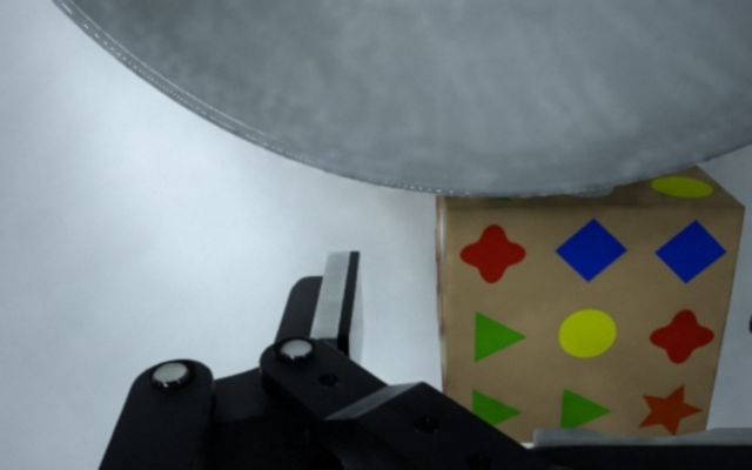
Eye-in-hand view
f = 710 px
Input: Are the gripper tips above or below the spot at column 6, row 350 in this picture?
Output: The gripper tips appear above the spot at column 6, row 350 in the picture.
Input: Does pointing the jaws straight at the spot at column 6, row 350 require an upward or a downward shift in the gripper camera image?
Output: In the camera picture, the jaws need to travel toward the spot at column 6, row 350 by going down.
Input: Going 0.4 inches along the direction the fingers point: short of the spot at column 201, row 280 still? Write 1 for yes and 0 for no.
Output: 1
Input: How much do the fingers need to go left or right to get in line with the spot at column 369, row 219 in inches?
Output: The horizontal offset in the image from the tool tip to the spot at column 369, row 219 is 1.6 inches left.
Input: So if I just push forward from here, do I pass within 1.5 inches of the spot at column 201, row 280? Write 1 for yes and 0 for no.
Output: 0
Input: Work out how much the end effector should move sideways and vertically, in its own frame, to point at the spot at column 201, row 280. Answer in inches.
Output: The sideways and vertical offset from the gripper's axis to the spot at column 201, row 280 is 3.5 inches left and 0.6 inches down.
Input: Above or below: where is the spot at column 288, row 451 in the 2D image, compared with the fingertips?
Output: The spot at column 288, row 451 appears below the fingertips in the 2D image.
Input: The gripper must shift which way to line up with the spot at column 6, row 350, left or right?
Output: In this image, the spot at column 6, row 350 sits on the gripper's left.
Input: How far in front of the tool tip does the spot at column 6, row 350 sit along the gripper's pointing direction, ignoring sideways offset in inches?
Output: Moving straight along its axis, the tool tip reaches the level of the spot at column 6, row 350 after 0.8 inches.
